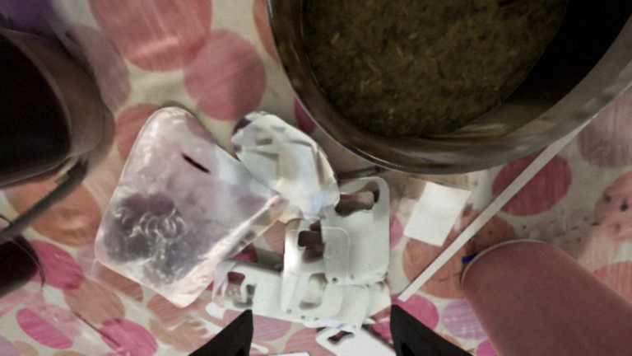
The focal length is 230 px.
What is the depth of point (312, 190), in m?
0.155
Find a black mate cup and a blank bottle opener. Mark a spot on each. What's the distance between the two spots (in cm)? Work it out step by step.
Black mate cup: at (591, 71), depth ≈ 5.1 cm
Blank bottle opener: at (355, 253), depth ≈ 17.3 cm
Gap across the image ≈ 8.5 cm
Depth gap = 17.3 - 5.1 = 12.2 cm
Distance = √(gap across the image² + depth gap²) = √(8.5² + 12.2²) = 14.9 cm
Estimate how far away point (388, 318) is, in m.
0.205
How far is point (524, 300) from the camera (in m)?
0.133
